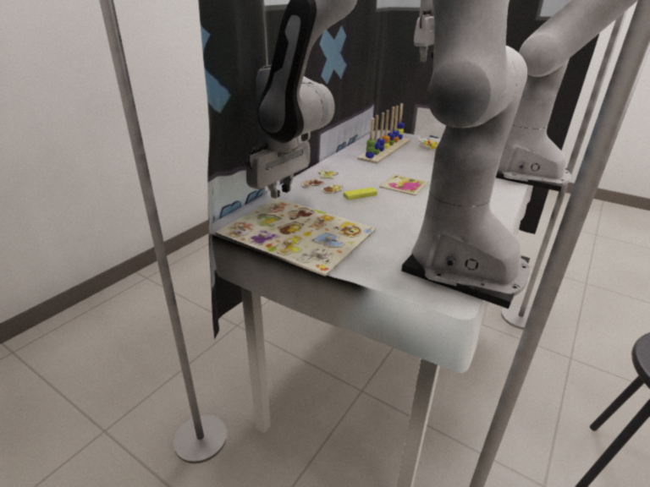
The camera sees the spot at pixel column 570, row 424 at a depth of 5 ft.
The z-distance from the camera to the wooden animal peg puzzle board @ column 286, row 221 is 3 ft.
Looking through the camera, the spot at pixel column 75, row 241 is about 6 ft away.
